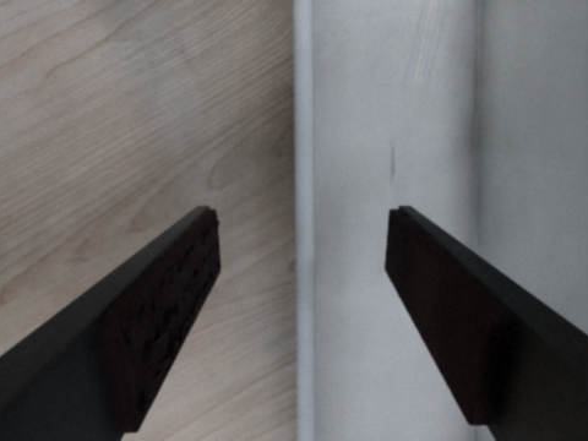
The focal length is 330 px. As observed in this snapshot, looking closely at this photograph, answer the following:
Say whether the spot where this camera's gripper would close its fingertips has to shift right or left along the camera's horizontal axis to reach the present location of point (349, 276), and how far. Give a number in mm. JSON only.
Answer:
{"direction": "right", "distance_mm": 27}

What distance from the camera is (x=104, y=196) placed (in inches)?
7.51

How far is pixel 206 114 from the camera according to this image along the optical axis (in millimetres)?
187

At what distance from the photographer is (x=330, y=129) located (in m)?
0.175

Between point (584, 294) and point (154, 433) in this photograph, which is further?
point (154, 433)

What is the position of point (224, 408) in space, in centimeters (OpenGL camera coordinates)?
(-4.0, -11.0, -19.6)

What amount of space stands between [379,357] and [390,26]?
173 millimetres

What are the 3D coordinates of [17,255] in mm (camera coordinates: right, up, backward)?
(-153, -19, -193)

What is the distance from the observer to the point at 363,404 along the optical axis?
0.181 metres

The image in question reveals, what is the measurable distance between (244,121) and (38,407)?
0.170 m

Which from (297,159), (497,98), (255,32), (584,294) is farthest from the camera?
(255,32)

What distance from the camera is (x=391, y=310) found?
6.95 inches

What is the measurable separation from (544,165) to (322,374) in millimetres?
147

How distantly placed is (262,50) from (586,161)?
158 mm

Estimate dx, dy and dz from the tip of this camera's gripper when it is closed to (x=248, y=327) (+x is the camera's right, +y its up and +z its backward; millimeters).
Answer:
(-29, -56, -96)

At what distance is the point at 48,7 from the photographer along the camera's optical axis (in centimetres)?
18.6

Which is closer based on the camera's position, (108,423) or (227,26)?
(108,423)

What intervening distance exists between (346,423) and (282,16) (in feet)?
0.746

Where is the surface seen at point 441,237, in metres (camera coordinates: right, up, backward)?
(0.032, -0.003, -0.069)

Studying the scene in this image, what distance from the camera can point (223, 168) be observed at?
0.189 m

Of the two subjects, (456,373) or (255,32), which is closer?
(456,373)

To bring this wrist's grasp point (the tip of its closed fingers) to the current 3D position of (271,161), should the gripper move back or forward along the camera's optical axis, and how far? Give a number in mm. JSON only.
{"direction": "forward", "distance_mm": 91}

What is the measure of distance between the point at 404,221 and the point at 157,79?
6.52 inches

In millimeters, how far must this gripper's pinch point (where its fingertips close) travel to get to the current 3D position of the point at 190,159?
117

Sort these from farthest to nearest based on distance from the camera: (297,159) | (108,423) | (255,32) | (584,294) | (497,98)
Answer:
1. (255,32)
2. (497,98)
3. (584,294)
4. (297,159)
5. (108,423)

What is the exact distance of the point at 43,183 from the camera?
191mm

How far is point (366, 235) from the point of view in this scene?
0.577 ft
